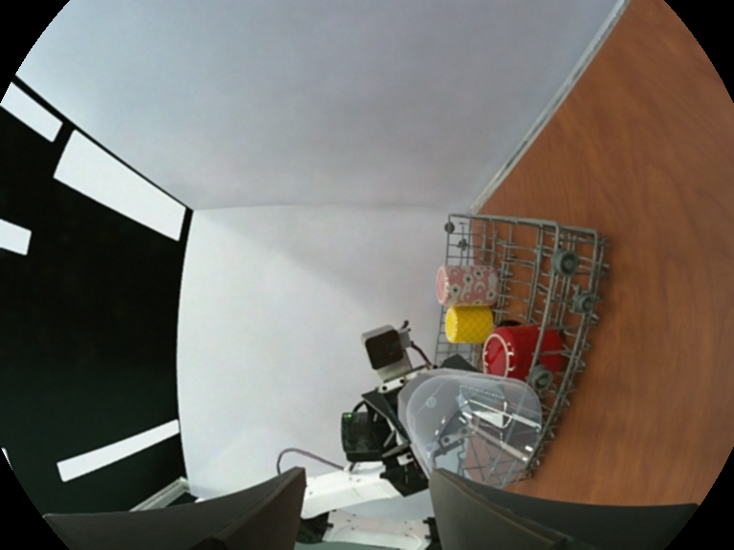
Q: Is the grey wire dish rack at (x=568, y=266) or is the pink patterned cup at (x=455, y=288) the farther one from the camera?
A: pink patterned cup
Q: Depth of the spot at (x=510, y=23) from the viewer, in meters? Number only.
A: 0.215
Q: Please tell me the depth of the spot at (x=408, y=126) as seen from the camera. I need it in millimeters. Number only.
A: 464
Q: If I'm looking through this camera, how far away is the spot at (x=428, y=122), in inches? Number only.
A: 17.6
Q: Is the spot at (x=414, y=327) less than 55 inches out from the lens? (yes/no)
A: yes
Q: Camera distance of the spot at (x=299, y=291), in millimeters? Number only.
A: 787
